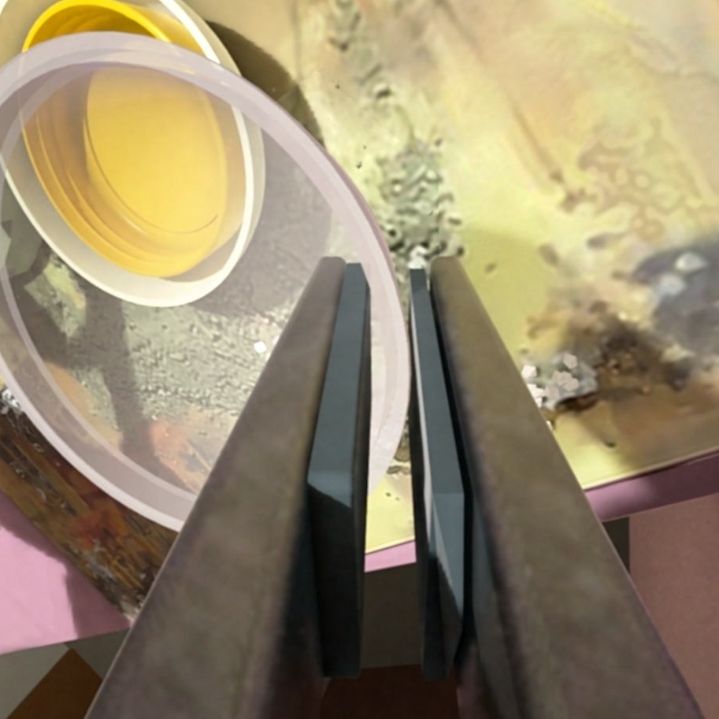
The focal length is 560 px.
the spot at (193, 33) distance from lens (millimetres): 117
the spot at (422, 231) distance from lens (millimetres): 145
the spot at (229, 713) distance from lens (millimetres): 23
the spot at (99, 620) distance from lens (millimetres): 343
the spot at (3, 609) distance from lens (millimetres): 396
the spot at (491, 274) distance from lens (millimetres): 145
